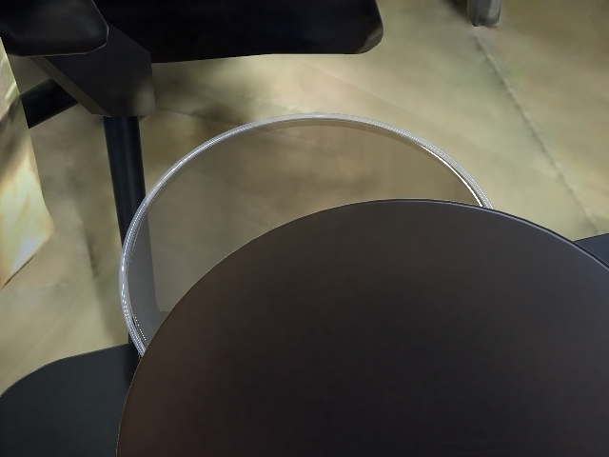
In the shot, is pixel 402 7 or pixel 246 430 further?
pixel 402 7

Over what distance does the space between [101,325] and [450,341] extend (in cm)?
124.0

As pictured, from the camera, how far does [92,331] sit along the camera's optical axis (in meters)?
1.42

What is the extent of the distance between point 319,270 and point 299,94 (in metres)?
1.41

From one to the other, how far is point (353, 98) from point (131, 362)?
43.39 inches

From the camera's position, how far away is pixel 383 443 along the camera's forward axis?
202 millimetres

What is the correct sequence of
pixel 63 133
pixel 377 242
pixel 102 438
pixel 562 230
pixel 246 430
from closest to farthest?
pixel 246 430
pixel 377 242
pixel 102 438
pixel 562 230
pixel 63 133

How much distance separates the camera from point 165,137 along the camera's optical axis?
158.5cm

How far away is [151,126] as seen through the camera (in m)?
1.60

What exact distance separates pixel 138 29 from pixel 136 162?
26.0 cm

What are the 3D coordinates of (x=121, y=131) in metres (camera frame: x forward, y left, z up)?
(1.406, 0.215, 0.113)

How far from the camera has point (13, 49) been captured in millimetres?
936

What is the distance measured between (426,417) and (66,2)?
79.3 centimetres

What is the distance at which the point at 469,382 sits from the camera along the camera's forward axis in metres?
0.21

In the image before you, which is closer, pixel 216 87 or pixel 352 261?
pixel 352 261

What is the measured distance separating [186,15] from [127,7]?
0.06 metres

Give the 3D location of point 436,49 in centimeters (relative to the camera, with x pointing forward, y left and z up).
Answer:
(166.2, -18.3, 24.7)

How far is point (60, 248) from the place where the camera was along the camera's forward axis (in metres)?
1.49

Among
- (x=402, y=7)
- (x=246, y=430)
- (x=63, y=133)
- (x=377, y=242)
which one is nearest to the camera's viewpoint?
(x=246, y=430)

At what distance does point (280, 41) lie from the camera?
1.16m

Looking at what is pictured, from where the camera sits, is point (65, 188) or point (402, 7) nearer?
point (65, 188)

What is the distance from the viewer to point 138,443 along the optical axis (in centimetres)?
20.3

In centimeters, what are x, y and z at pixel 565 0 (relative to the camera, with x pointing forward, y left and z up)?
(171.1, -37.3, 32.5)
